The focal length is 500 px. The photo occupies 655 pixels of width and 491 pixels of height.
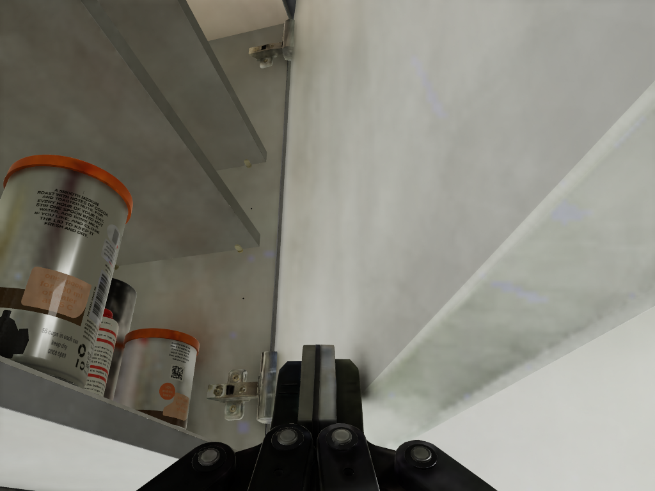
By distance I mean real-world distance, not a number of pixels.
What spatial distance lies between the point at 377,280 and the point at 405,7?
3.23 inches

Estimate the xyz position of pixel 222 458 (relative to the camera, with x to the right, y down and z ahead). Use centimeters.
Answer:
(-2.4, 4.9, 11.5)

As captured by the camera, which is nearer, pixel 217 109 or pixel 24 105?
pixel 24 105

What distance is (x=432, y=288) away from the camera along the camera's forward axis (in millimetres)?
106

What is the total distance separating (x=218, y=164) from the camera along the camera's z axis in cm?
68.9

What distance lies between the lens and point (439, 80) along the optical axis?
114mm

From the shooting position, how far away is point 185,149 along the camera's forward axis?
0.47 m

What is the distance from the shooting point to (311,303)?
0.29m

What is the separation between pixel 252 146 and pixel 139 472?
0.41m

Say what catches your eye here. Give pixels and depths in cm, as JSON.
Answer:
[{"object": "orange lid", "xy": [120, 190], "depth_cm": 32.1}]

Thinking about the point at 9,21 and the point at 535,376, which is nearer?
the point at 9,21

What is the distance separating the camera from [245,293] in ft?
1.93

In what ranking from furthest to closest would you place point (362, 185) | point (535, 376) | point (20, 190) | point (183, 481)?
point (535, 376) > point (20, 190) > point (362, 185) > point (183, 481)

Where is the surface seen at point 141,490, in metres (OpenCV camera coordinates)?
(-0.040, 0.053, 0.108)

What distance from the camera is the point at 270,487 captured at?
10.8 cm

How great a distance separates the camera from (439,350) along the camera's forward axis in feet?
0.36

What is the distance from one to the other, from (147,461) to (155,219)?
0.941 ft

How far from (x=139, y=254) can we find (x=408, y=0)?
0.56 m
